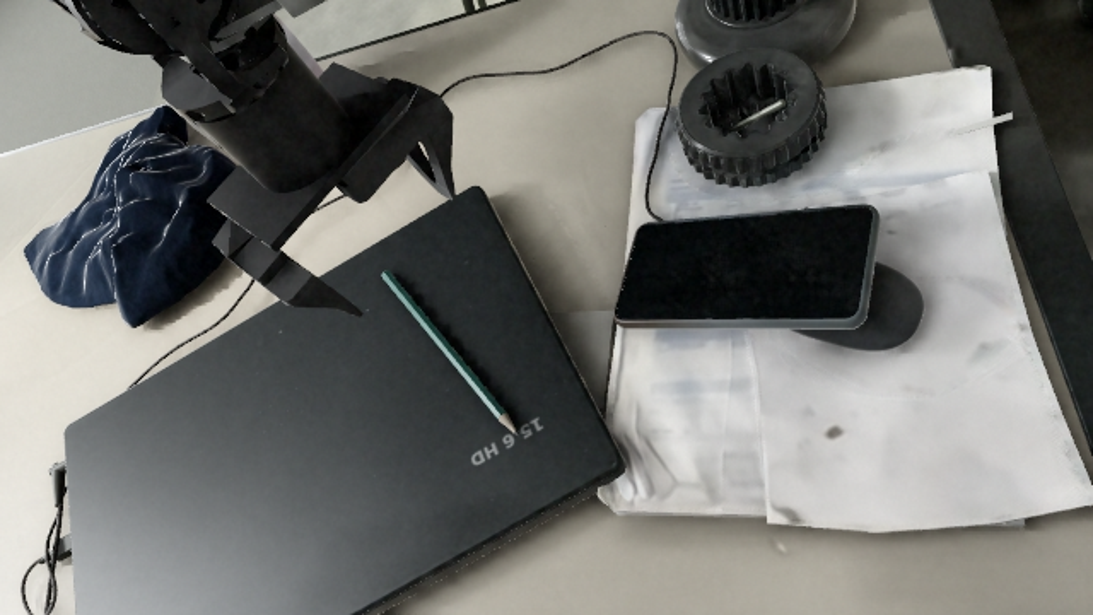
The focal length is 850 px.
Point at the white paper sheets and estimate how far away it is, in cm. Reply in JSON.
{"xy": [972, 363], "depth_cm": 46.8}
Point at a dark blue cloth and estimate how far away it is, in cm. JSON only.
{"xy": [137, 183], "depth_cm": 72.5}
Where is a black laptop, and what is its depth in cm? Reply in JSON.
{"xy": [335, 434], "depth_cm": 57.3}
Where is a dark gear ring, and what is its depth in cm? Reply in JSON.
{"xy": [719, 93], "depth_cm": 59.3}
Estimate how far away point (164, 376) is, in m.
0.65
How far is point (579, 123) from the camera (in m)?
0.66
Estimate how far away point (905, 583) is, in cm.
43.6
